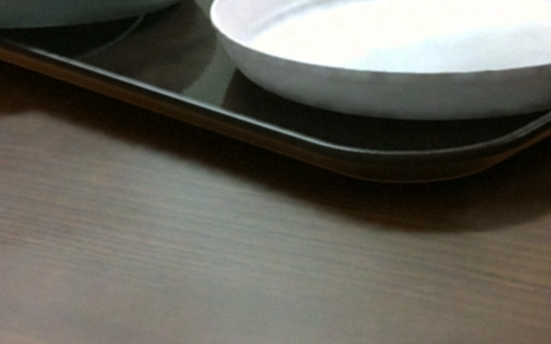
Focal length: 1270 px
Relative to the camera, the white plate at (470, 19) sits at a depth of 21in.
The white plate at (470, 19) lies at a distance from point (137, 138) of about 6in.
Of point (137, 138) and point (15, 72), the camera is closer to point (137, 138).
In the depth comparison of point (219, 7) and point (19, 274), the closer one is point (19, 274).
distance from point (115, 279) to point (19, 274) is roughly 1in
